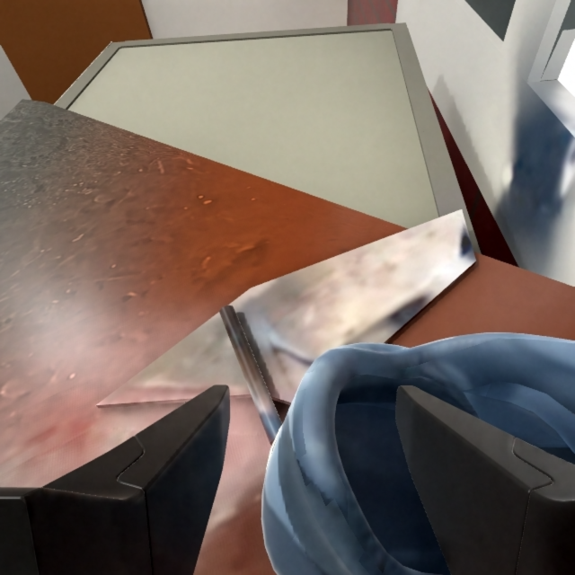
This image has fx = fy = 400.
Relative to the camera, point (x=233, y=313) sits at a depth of 0.249 m.
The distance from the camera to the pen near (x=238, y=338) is 0.236 m.
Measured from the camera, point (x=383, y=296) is 0.262 m away.
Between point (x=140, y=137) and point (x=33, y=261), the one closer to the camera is point (x=33, y=261).
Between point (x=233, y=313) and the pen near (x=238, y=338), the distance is 0.020 m.
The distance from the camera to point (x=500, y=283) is 0.270 m.
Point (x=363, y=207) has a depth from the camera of 0.368 m.
